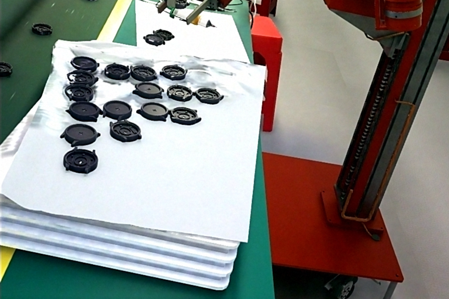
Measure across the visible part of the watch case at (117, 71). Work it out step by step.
Real span ≈ 4.9 cm
Opposite edges: (104, 69), (130, 74)
Span in the image = √((130 - 104)² + (74 - 69)²) = 26 px
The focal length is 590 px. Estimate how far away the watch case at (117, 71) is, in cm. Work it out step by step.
Depth = focal length · real span / span in the image = 590 · 4.9 / 26 = 111.2 cm
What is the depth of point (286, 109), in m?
3.032
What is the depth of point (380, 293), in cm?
199.8
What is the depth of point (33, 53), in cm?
136.8
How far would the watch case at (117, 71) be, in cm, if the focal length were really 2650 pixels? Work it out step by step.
Depth = focal length · real span / span in the image = 2650 · 4.9 / 26 = 499.4 cm
